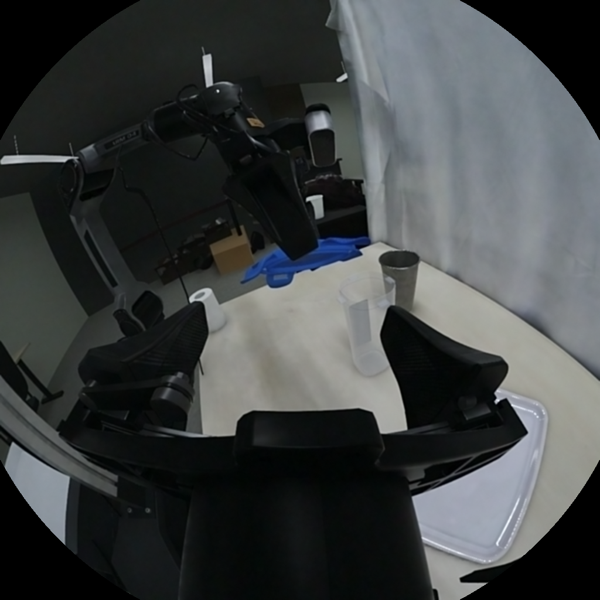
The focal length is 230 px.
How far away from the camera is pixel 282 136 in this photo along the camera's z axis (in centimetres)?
19.4

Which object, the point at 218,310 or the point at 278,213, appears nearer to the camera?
the point at 278,213

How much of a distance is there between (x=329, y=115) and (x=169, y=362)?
9.18 inches

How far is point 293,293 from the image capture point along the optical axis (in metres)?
0.666

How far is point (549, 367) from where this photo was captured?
0.244m

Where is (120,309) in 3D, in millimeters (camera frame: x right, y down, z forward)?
(-312, 16, 323)

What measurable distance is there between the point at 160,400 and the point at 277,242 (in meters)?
0.132

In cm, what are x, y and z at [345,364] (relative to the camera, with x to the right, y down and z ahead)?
(8.5, 12.0, 41.7)

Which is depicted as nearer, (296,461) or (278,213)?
(296,461)

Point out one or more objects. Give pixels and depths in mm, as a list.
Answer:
- blue lid (326, 251): 173 mm

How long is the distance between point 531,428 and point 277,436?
0.426 metres

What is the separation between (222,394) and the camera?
42.2 centimetres

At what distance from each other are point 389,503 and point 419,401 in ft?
0.213

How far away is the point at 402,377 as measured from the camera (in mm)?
102

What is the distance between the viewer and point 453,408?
0.202 feet

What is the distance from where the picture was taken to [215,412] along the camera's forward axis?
38.7 centimetres

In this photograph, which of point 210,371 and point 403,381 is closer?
point 403,381

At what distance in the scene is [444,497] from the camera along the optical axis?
179 millimetres
